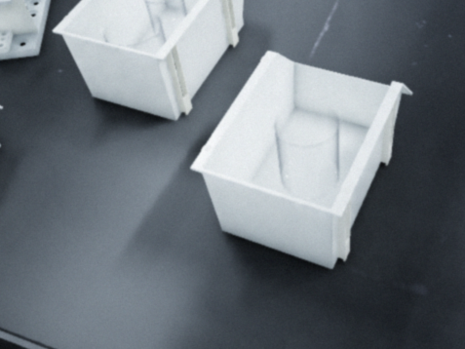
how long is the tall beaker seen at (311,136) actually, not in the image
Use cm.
11.3 cm.
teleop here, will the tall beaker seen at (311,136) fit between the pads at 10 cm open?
Yes.
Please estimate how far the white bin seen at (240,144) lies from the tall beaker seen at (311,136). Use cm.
8.9 cm.
